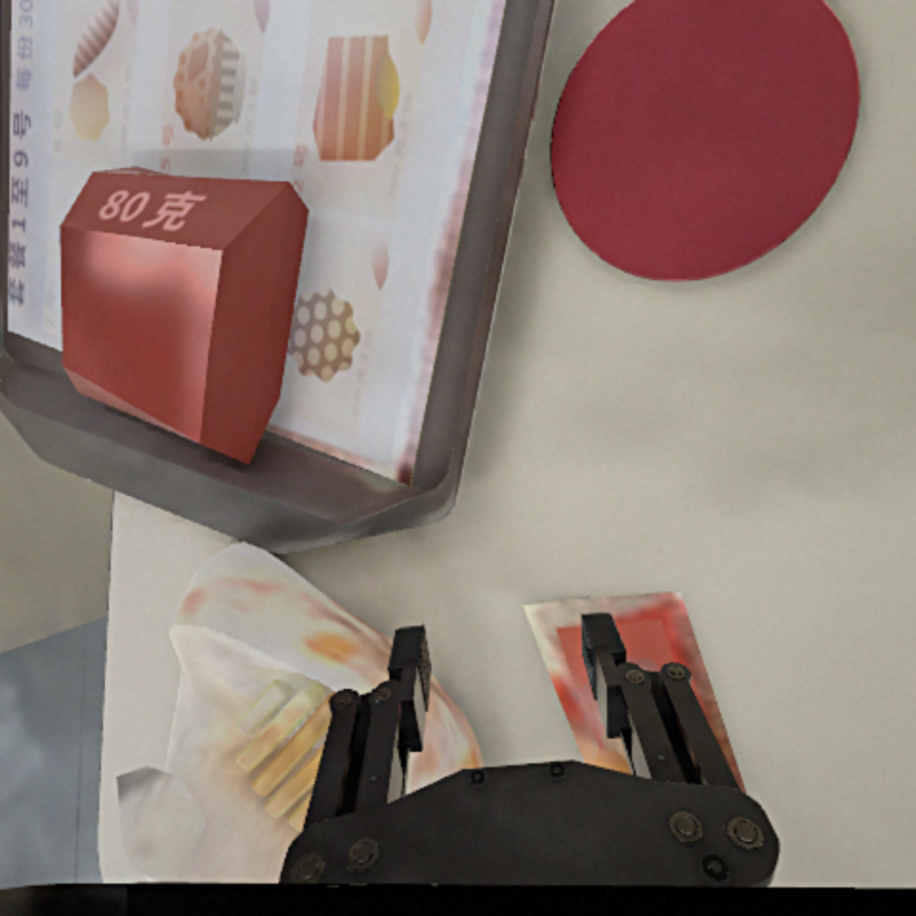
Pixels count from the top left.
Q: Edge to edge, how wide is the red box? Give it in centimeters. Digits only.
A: 10.4
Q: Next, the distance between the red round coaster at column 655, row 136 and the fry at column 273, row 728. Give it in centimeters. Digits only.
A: 25.9
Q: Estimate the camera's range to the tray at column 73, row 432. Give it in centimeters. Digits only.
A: 28.4
